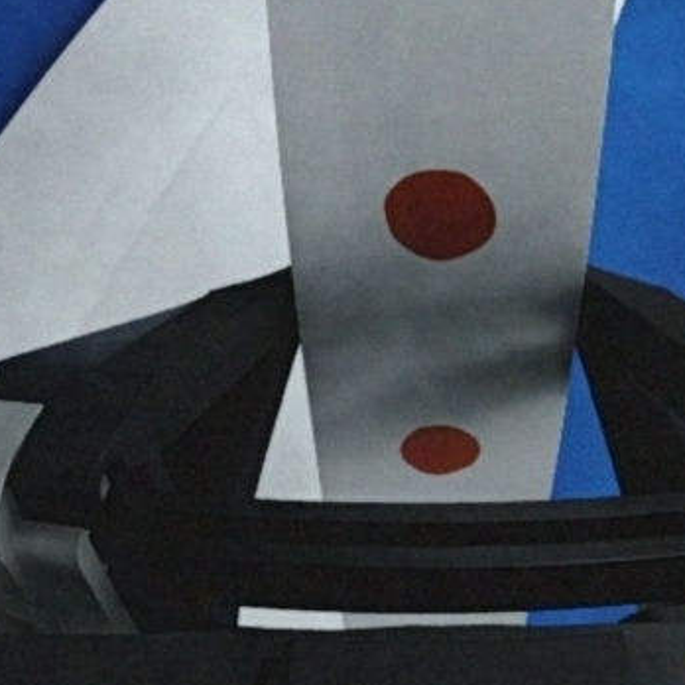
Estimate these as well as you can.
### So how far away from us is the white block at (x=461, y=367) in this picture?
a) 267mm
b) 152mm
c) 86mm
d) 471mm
b)

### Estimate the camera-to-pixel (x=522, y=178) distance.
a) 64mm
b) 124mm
b)

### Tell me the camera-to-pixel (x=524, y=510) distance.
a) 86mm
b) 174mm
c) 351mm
a)

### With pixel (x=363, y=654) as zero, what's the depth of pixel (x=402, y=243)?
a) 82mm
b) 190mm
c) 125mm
a)

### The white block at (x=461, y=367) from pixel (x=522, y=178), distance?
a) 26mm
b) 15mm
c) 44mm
c)

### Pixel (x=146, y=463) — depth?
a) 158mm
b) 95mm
b)

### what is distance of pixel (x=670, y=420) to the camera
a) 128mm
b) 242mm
a)

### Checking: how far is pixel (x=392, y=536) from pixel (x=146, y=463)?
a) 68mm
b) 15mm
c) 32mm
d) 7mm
c)

